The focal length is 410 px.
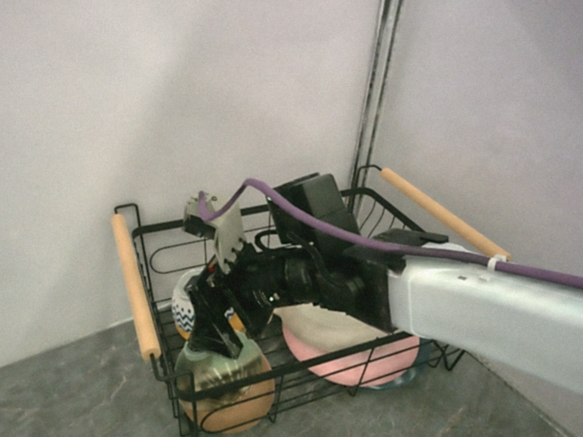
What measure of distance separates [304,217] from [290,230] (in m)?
0.077

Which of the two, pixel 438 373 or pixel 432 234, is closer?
pixel 432 234

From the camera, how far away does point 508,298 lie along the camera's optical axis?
249 millimetres

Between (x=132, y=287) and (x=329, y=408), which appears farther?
(x=329, y=408)

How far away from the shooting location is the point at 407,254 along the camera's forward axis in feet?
0.989

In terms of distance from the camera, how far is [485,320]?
0.858 feet

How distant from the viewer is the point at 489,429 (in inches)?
22.41

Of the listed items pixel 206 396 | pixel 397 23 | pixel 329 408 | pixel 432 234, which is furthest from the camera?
pixel 397 23

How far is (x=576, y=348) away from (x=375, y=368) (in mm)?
370

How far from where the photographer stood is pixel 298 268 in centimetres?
39.2

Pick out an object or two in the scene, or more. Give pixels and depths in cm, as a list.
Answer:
- black wire basket (135, 282): 45.1 cm
- blue plate (394, 384): 57.1 cm

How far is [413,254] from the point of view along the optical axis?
298 millimetres

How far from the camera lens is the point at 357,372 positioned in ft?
1.851

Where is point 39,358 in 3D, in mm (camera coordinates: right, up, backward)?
(-380, -211, -576)

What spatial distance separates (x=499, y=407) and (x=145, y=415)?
19.10 inches

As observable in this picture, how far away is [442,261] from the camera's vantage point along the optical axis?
0.966 feet

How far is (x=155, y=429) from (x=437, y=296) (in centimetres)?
42.0

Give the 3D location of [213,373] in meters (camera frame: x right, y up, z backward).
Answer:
(-0.093, -0.186, -0.479)
